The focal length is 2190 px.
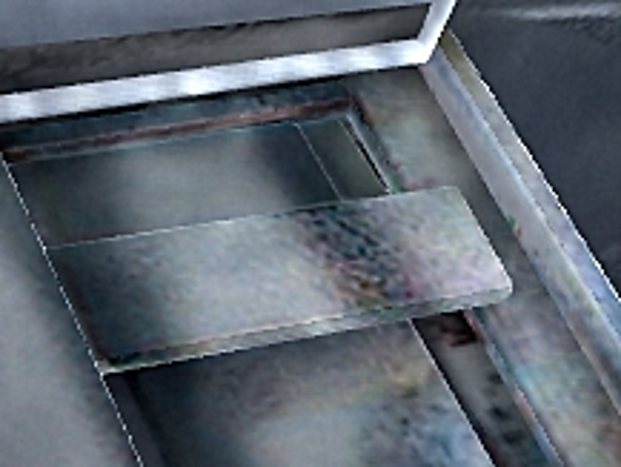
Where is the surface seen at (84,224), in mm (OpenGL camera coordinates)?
(-27, 1, -265)

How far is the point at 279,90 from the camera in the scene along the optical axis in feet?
0.941

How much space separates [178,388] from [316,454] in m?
0.017

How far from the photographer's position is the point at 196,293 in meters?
0.252

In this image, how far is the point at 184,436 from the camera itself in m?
0.246

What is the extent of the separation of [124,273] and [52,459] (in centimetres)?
3.1

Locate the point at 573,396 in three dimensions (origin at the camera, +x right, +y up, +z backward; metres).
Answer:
(0.032, -0.020, -0.262)

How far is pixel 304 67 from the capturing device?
0.259 m

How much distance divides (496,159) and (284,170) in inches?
1.06

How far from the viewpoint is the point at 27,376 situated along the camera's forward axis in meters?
0.234

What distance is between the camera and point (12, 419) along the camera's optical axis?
23.0cm

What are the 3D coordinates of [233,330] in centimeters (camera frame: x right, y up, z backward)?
(-0.9, -1.1, -25.0)

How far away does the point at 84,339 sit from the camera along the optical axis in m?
0.239

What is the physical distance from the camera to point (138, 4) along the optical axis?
24.7 centimetres

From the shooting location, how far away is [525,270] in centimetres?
27.3
